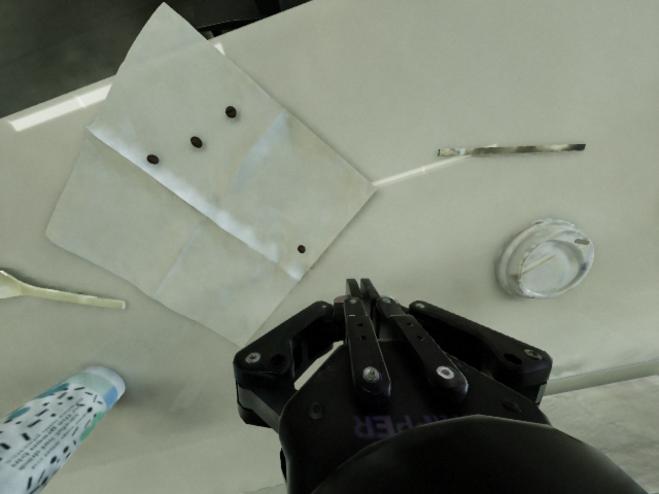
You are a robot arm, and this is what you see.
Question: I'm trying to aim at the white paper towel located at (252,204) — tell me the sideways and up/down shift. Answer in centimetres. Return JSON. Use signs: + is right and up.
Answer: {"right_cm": -9.8, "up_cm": 6.8}

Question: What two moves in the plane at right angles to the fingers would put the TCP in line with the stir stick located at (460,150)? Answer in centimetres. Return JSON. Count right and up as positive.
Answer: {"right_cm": 10.4, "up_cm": 11.8}

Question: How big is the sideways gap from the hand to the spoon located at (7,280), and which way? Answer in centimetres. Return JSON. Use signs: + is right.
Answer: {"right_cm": -37.2}

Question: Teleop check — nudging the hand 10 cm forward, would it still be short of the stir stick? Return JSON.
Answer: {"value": false}

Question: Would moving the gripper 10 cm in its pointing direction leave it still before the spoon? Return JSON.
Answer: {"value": false}

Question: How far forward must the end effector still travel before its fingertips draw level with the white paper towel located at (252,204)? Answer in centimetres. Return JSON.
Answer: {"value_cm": 5.2}

